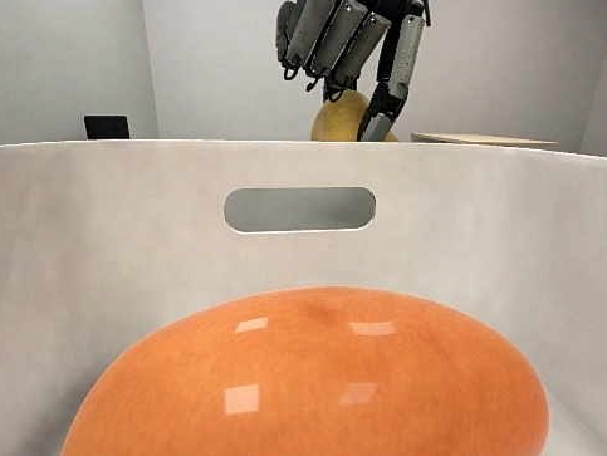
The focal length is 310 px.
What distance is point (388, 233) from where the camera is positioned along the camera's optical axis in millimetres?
149

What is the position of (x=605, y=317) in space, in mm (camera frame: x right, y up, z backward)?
(100, -29, -98)

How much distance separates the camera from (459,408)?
0.067 meters

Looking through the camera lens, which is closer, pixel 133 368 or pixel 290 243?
pixel 133 368

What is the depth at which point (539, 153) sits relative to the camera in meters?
0.119

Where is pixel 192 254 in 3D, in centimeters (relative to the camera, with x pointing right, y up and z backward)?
(-4.9, -1.1, -14.2)

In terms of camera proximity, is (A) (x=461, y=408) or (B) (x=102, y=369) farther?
(B) (x=102, y=369)

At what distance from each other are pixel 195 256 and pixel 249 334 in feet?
0.277

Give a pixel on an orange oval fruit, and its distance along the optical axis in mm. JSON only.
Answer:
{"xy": [184, 422], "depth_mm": 57}

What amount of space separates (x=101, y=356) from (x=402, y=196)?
14.7 centimetres

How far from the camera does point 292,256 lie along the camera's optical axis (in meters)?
0.147

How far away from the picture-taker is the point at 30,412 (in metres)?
0.104

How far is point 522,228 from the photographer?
5.08 inches

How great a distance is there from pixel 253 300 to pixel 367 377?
3.3 centimetres

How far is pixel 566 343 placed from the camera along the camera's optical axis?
0.111 meters

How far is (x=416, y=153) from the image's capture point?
140mm

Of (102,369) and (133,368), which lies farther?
(102,369)
